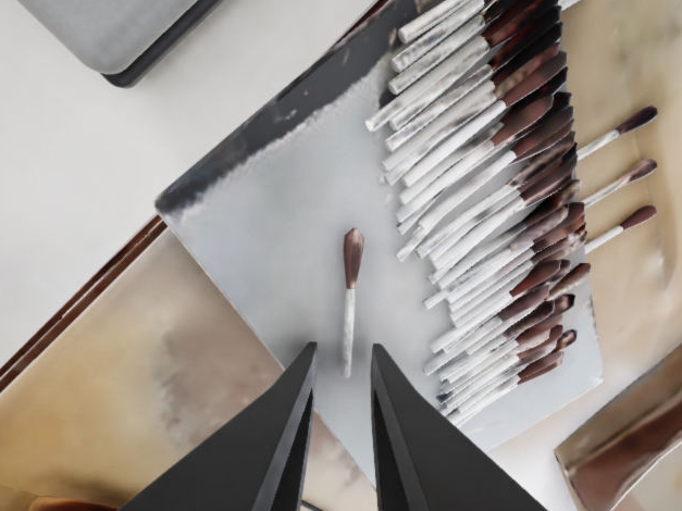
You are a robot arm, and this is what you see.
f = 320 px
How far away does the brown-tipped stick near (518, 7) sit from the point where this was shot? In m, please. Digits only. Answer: 0.084
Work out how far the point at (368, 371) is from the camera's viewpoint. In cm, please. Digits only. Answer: 12.3
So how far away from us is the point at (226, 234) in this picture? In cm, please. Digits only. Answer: 9.2
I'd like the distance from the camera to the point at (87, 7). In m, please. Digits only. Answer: 0.468
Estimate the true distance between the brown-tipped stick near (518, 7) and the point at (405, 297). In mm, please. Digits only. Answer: 89
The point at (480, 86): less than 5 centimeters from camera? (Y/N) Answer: N
